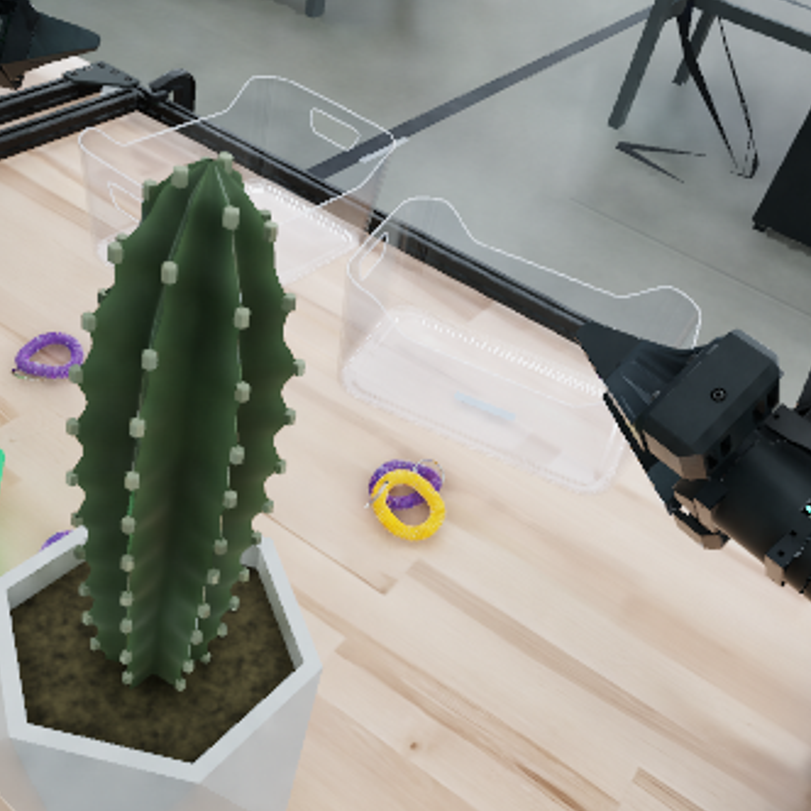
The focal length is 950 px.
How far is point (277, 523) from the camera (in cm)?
65.4
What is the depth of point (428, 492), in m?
0.677
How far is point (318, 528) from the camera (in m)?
0.657
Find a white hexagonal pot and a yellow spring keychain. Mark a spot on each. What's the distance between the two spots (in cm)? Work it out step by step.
White hexagonal pot: pixel (157, 582), depth ≈ 34.4 cm
Yellow spring keychain: pixel (392, 523), depth ≈ 65.8 cm
Difference across the image ≈ 10.1 cm
Depth difference = 65.8 - 34.4 = 31.4 cm
Total distance = √(difference across the image² + depth difference²) = √(10.1² + 31.4²) = 33.0 cm
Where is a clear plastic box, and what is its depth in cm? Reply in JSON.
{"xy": [438, 330], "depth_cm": 84.4}
